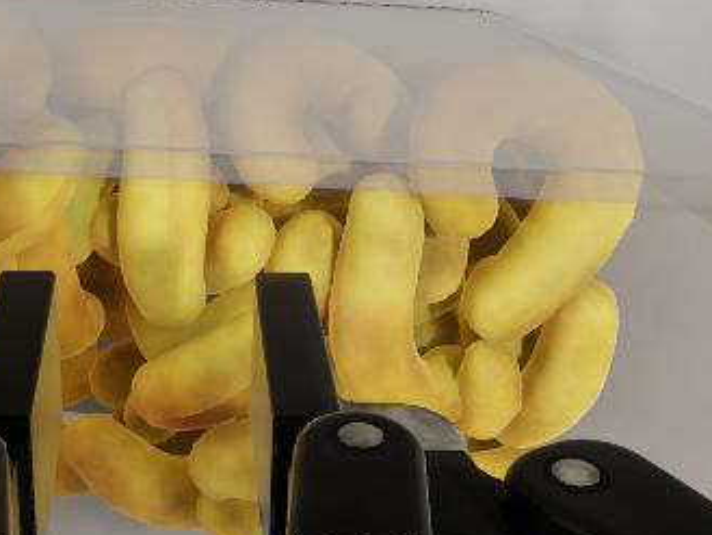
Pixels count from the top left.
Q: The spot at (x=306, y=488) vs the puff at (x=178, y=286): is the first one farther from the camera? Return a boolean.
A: False
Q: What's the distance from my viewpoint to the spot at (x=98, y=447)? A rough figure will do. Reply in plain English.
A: 23 centimeters from the camera.
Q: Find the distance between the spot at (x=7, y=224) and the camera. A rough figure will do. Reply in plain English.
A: The spot at (x=7, y=224) sits about 21 centimeters away.
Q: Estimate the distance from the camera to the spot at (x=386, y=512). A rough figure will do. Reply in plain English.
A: Approximately 12 centimeters.
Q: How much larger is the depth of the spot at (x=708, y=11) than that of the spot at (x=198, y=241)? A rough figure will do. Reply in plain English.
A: Approximately 4 centimeters.
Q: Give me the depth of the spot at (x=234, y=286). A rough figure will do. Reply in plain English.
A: It's 23 centimeters away.
